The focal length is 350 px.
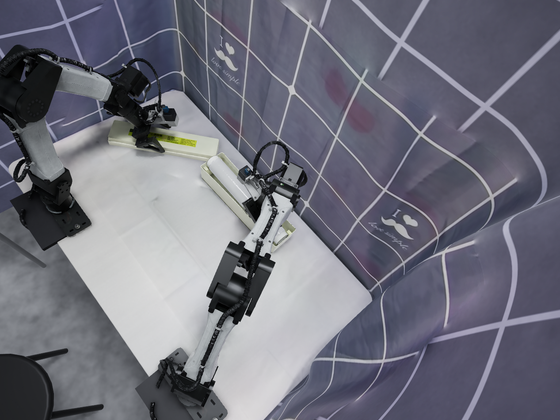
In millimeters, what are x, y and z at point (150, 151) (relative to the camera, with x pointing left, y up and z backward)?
(417, 188, -1113)

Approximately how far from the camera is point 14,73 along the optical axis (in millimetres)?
691

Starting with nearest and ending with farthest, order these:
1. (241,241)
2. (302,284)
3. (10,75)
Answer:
(241,241)
(10,75)
(302,284)

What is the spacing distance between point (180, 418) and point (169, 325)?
0.710 ft

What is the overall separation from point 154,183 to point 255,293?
0.611 meters

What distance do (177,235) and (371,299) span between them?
23.99 inches

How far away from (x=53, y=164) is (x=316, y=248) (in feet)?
2.432

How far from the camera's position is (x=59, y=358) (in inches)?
57.46

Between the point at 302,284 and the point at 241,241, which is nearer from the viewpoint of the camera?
the point at 241,241

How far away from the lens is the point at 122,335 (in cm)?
87.9

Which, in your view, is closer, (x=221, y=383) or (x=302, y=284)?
(x=221, y=383)

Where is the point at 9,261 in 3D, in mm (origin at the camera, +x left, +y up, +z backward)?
(1234, -235, -1580)

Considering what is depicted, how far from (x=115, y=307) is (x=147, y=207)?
0.294 metres

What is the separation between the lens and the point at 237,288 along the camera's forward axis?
633mm

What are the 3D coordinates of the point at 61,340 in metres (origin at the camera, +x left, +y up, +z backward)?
(0.939, -0.560, -1.488)

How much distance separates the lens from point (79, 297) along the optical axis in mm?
1572

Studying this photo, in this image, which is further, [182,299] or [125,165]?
[125,165]

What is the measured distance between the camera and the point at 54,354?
1352 millimetres

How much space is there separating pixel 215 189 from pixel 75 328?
101.0 centimetres

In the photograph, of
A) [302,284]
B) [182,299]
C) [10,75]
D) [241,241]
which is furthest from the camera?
[302,284]

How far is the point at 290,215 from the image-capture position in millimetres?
1114

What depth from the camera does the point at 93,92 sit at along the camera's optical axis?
826mm

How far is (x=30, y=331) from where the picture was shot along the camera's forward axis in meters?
1.481
